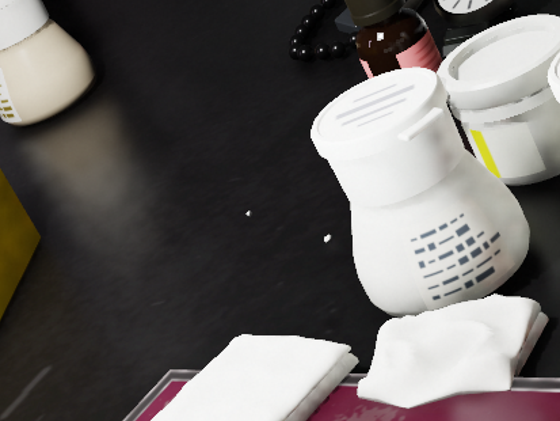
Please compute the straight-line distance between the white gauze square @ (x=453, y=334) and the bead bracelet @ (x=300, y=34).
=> 0.283 m
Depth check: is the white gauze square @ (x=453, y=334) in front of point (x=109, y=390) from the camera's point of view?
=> yes
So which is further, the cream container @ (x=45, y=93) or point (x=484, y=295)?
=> the cream container @ (x=45, y=93)
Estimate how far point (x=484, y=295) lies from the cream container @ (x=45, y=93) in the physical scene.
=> 0.345 m
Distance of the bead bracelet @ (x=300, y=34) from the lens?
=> 0.691 m
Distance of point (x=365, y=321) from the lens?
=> 0.475 m
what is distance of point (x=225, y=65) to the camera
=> 0.714 m
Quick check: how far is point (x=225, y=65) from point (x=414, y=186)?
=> 0.282 m
